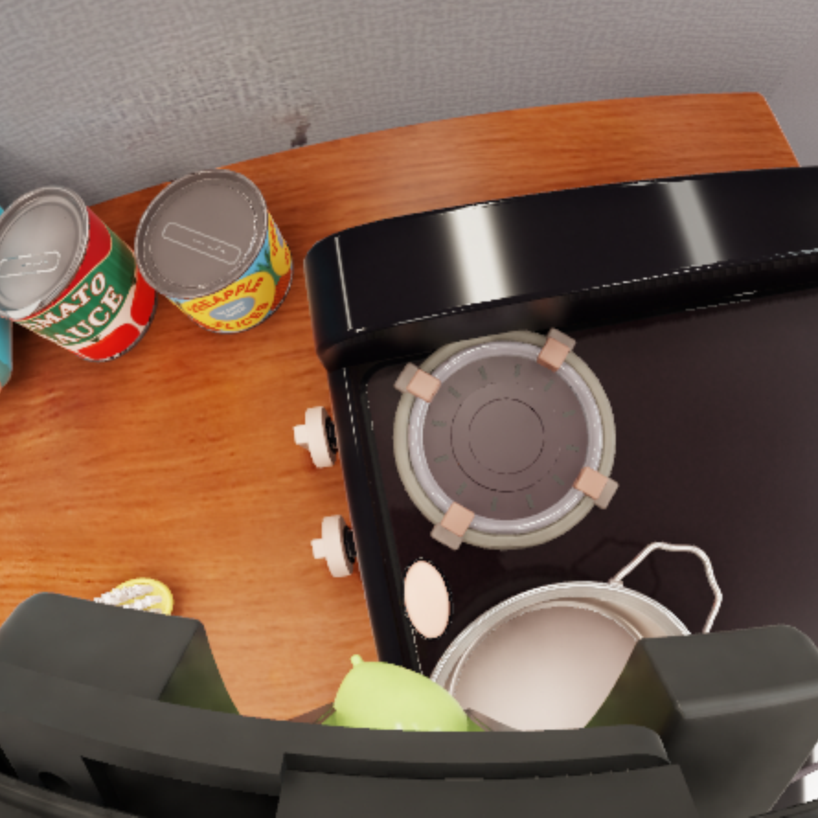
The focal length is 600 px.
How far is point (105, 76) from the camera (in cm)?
23.5
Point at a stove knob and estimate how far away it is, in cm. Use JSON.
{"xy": [320, 454], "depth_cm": 25.2}
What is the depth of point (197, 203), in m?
0.268
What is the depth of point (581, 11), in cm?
26.1
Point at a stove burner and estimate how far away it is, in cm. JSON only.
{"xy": [506, 412], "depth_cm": 23.5}
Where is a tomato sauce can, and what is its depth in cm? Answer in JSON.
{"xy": [102, 267], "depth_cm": 25.1}
